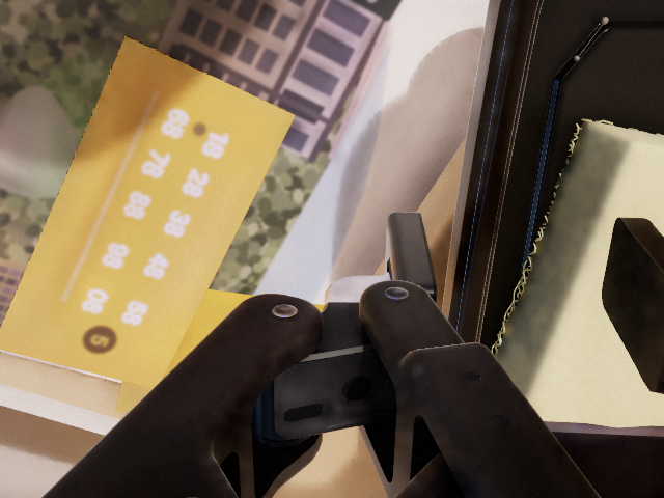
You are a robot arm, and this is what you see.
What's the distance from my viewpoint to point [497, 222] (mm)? 166 mm.
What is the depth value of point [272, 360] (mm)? 108 mm.
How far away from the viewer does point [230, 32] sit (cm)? 20.3 cm.
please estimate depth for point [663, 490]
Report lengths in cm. 8.6 cm.
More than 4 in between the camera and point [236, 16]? Yes.
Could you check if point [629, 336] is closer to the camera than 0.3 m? Yes.
